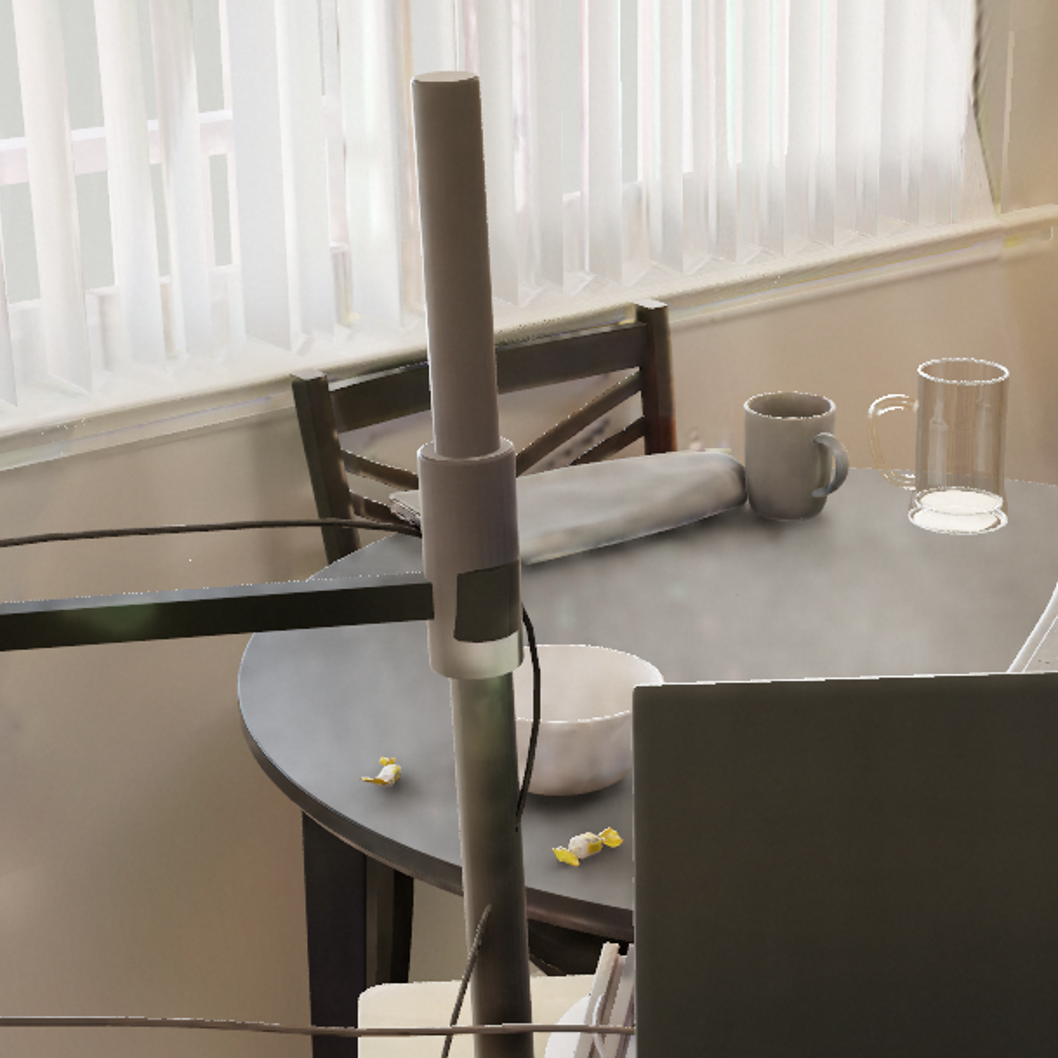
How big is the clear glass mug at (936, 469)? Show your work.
Physical size ~ 17.0 cm
Edge pixels: (936, 531), (938, 359)
Apparent size = sqrt((938 - 936)**2 + (531 - 359)**2) = 172 px
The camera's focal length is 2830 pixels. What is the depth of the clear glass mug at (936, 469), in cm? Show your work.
Distance from the camera = focal length * physical size / apparent size = 2830 * 17.0 / 172 = 279.7 cm
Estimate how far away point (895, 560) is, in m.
2.685
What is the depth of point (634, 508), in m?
2.716
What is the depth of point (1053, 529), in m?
2.780
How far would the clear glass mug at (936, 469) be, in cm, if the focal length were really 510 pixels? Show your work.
Distance from the camera = focal length * physical size / apparent size = 510 * 17.0 / 172 = 50.4 cm
